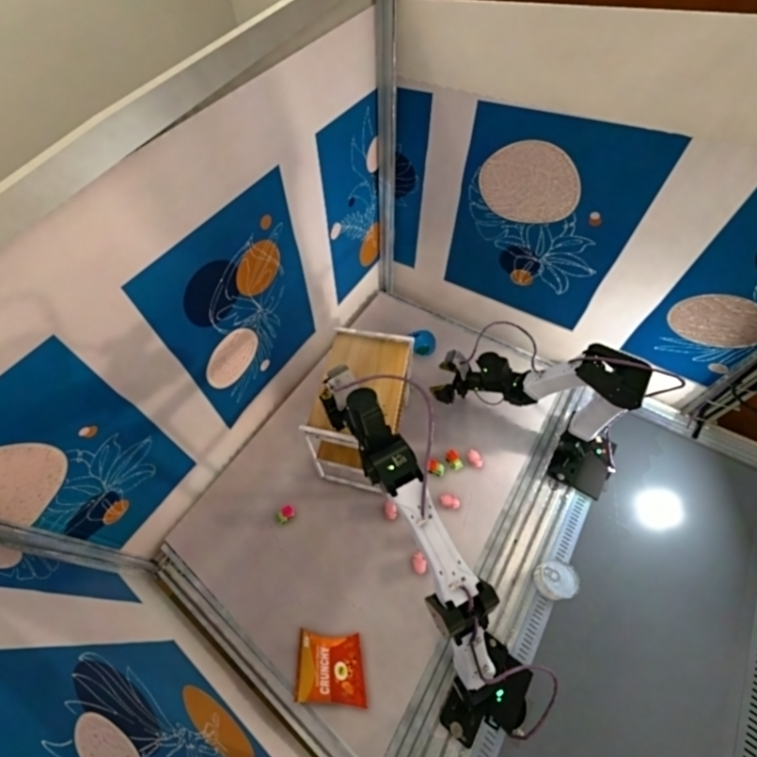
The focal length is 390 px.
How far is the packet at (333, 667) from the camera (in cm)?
90.6
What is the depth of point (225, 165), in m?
0.751
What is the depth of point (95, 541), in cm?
91.8
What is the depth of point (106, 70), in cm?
172.1
